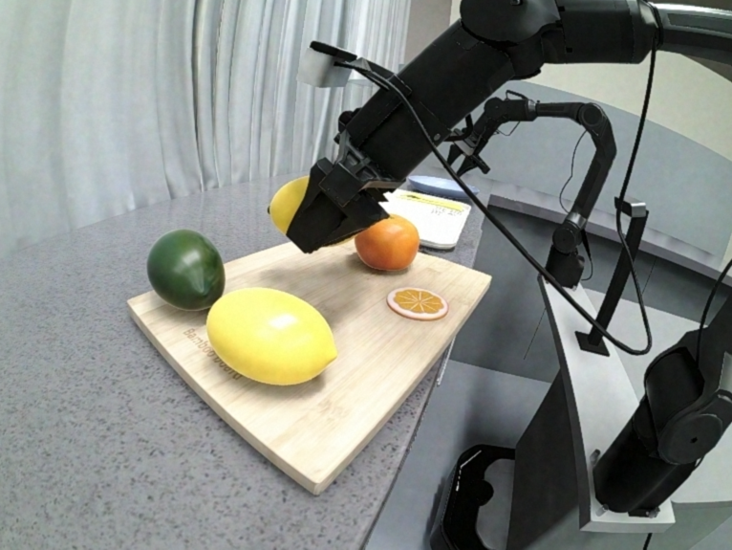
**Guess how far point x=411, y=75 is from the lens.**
186mm.

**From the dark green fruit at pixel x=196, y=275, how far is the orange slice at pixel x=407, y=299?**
181mm.

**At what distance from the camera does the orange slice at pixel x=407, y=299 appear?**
296mm.

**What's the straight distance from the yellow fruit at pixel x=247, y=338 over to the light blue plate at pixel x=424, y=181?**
976mm.

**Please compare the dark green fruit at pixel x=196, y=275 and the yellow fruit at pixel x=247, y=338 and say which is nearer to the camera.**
The yellow fruit.

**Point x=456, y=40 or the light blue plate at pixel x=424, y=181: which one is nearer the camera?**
Point x=456, y=40.

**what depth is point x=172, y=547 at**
95mm.

